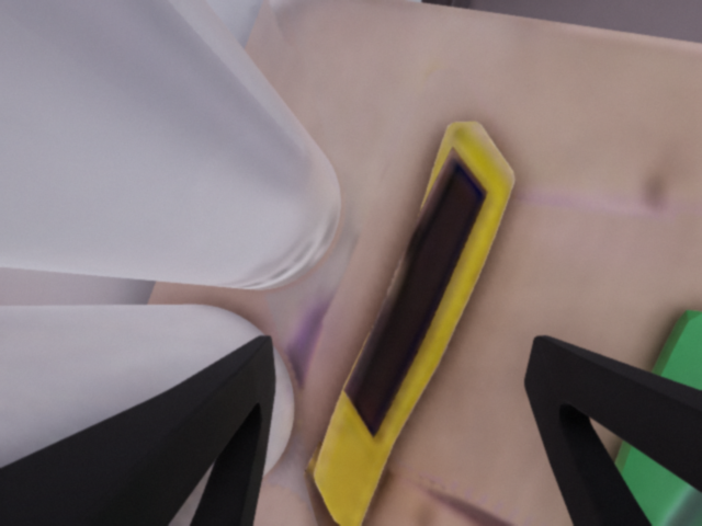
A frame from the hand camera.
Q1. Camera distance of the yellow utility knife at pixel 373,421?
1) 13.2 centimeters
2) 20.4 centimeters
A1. 1)

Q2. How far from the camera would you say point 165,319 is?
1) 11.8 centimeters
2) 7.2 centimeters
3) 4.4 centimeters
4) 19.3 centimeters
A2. 1)

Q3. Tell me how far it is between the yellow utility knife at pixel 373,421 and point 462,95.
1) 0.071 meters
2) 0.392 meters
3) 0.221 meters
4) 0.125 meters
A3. 4)

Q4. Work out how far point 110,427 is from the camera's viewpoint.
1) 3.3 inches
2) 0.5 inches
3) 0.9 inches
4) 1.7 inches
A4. 4)

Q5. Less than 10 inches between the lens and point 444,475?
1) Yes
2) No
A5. 1)

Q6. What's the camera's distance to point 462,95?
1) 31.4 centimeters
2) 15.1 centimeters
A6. 2)

